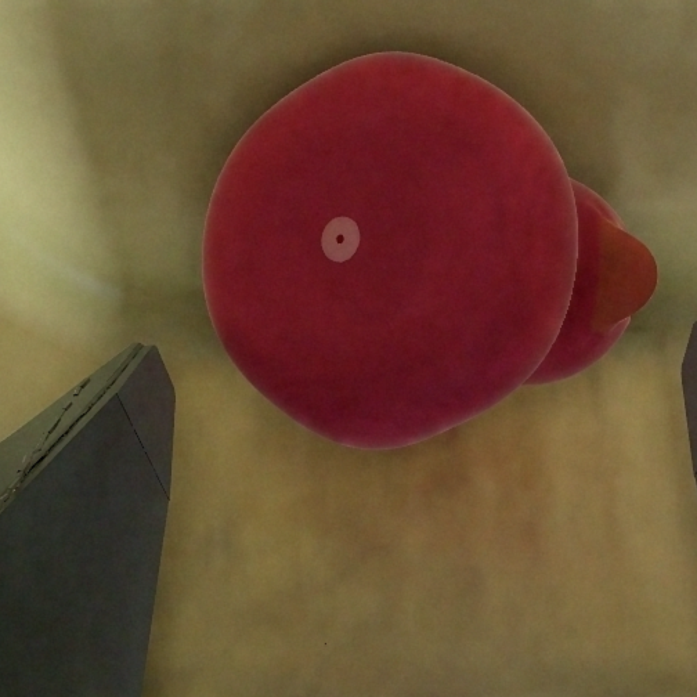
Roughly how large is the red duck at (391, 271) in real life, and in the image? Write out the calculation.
Physical span ≈ 4.4 cm
Opposite edges: (256, 389), (547, 135)
Span in the image = √((547 - 256)² + (389 - 135)²) = 386 px
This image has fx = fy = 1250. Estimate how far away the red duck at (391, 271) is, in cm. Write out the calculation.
Distance = focal length × physical span / span in the image = 1250 × 4.4 / 386 = 14.2 cm
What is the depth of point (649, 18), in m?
0.149
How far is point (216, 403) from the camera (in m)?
0.177
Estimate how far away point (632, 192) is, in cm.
16.7
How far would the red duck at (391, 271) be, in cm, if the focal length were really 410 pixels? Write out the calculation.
Distance = focal length × physical span / span in the image = 410 × 4.4 / 386 = 4.7 cm
